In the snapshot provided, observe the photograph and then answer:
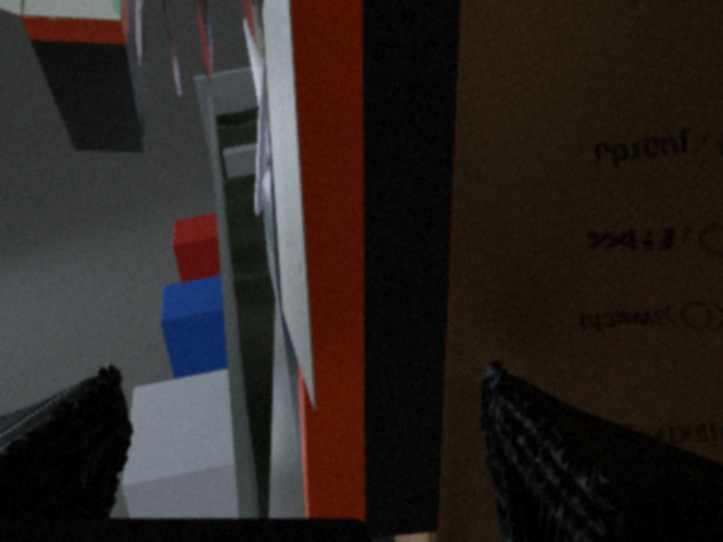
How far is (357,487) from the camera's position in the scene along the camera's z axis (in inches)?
10.89

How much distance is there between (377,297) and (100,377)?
0.092 metres

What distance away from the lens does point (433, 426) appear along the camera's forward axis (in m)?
0.270

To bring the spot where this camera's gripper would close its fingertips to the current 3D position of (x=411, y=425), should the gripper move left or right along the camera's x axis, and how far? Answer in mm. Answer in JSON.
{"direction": "right", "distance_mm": 26}

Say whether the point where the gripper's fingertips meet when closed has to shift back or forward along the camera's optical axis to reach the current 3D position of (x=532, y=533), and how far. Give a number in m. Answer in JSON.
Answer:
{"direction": "back", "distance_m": 0.023}

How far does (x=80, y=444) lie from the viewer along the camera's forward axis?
0.515 ft

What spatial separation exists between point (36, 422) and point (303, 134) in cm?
10.4

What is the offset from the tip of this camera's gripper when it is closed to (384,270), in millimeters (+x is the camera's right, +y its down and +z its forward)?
(17, -26, 52)

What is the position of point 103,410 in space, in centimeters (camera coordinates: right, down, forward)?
(-4.8, 2.6, 17.4)

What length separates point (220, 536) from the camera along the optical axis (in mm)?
107

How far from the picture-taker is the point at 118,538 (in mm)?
106

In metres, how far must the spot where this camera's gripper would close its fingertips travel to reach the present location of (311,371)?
0.012

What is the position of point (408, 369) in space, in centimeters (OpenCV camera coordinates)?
(1.3, 2.7, 26.0)

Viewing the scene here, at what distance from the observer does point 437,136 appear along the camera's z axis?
23.0cm

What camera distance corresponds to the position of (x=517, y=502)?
17.0 centimetres

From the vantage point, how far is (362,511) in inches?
11.07

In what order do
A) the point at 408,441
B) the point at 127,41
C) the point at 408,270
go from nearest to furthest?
the point at 408,270 < the point at 408,441 < the point at 127,41

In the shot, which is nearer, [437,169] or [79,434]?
[79,434]

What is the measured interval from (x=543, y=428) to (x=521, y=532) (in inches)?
1.17

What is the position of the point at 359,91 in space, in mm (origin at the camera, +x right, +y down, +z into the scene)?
(-1, -43, 222)

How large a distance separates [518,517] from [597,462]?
0.156 feet

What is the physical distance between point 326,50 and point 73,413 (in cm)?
10.4

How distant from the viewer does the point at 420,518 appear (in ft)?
0.938

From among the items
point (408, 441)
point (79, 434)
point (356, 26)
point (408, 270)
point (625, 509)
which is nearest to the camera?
point (625, 509)

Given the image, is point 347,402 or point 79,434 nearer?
point 79,434
